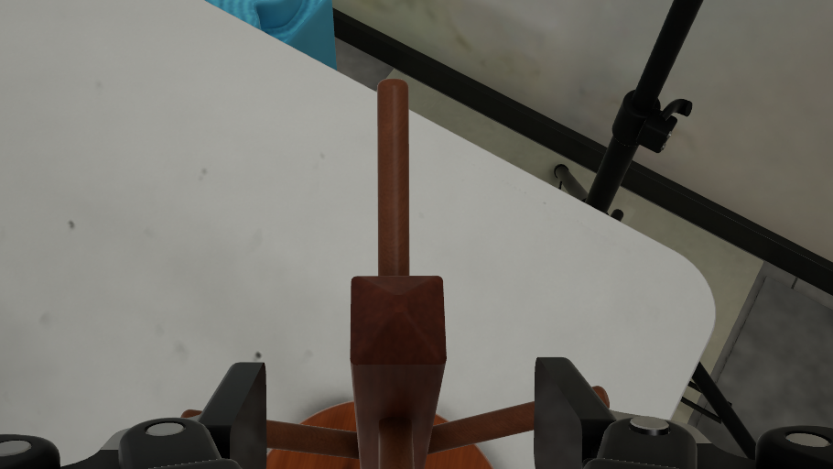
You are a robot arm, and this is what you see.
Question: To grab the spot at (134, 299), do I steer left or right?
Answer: left

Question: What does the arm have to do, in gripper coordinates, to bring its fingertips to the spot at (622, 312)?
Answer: right: 0.146 meters, then down: 0.062 meters, then forward: 0.365 meters

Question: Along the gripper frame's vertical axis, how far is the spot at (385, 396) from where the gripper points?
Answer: down: 0.011 meters

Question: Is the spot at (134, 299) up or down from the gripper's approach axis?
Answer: down

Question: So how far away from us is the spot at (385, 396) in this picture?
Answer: 0.207 meters

